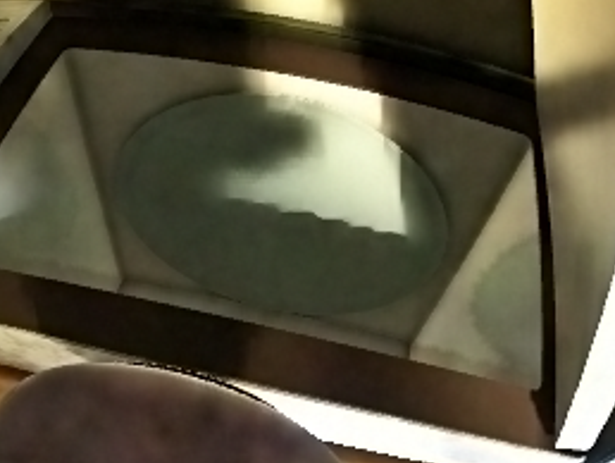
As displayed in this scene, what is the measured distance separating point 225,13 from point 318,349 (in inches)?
11.28

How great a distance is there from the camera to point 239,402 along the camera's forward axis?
0.12m

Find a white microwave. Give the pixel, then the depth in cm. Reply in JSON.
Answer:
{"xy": [315, 199], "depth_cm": 53.2}

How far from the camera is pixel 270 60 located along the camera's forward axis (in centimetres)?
43.8

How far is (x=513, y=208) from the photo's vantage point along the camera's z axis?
44.3 centimetres

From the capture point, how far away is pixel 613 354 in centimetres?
19.8

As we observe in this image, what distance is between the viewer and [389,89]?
0.43 m

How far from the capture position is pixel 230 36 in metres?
0.45

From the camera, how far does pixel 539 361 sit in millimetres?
322

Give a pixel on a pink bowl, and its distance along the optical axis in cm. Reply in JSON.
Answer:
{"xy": [137, 433], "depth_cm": 10.1}

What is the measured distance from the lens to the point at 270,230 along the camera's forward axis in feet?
1.90

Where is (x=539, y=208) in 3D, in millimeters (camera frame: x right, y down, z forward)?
(157, -20, 386)

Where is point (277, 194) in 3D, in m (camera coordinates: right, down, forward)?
(-0.026, -0.033, 0.535)

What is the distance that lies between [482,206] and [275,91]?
20.0cm
